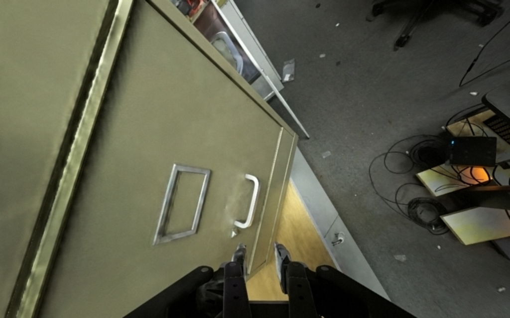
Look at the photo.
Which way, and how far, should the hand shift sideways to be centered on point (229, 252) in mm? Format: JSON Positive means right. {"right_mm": -53}
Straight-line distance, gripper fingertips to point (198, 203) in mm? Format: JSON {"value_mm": 100}
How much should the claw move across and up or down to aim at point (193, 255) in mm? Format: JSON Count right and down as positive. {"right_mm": -91, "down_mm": 22}
